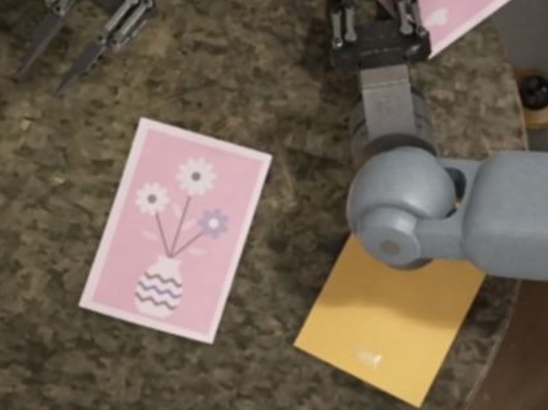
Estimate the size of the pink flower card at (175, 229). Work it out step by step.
Real size ≈ 18.7 cm
Opposite edges: (145, 325), (205, 136)
Size in the image = √((205 − 145)² + (325 − 136)²) = 198 px
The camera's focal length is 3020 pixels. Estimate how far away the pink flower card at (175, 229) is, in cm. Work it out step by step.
Depth = focal length × real size ÷ size in the image = 3020 × 18.7 ÷ 198 = 285.2 cm
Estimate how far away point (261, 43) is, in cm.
284.5
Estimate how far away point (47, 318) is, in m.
2.78
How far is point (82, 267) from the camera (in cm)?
279.3
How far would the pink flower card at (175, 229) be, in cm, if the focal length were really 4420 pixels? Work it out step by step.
Depth = focal length × real size ÷ size in the image = 4420 × 18.7 ÷ 198 = 417.4 cm
